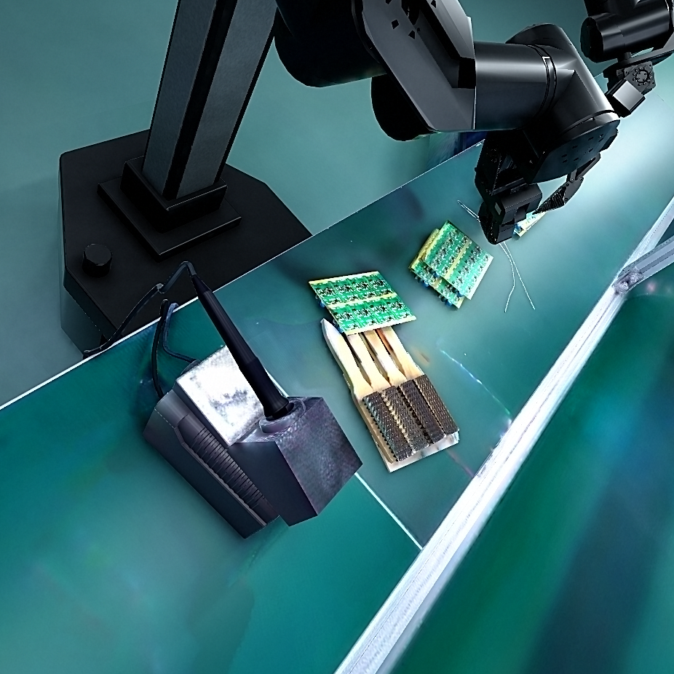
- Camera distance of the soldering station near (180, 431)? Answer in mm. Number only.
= 486
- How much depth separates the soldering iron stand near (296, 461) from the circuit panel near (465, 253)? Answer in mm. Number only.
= 437
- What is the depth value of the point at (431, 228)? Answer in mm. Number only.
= 916
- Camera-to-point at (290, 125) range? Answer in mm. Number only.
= 2075
